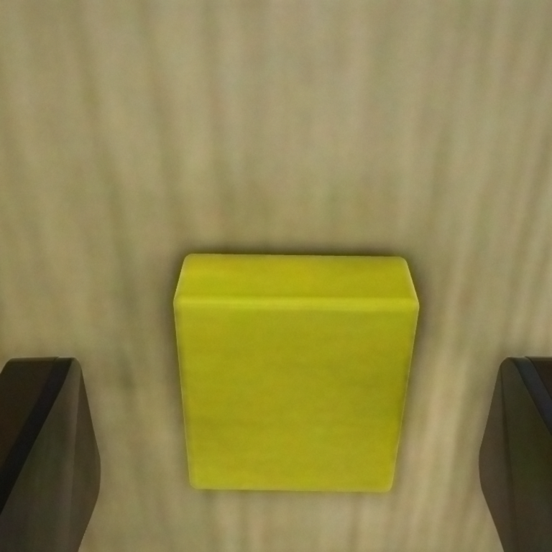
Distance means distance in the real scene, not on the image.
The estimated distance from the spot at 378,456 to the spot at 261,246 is 32 mm.
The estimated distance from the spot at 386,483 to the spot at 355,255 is 32 mm.
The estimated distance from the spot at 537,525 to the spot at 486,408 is 32 mm.
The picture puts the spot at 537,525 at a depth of 66 mm.
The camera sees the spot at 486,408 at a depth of 97 mm.
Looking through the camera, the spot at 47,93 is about 73 mm away.
